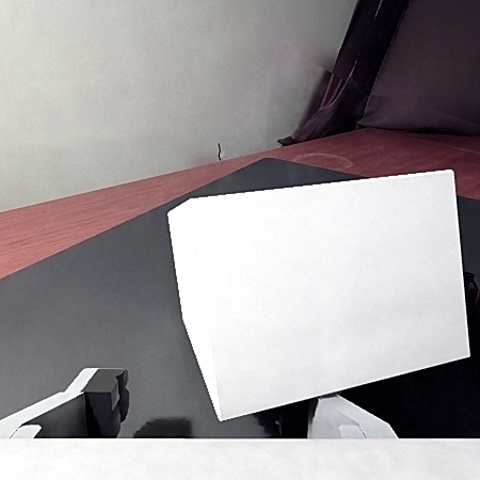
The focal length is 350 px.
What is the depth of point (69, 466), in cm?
6.7
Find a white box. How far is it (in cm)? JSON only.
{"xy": [384, 299], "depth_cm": 10.7}
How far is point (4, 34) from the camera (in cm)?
30.0
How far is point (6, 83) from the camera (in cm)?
31.4
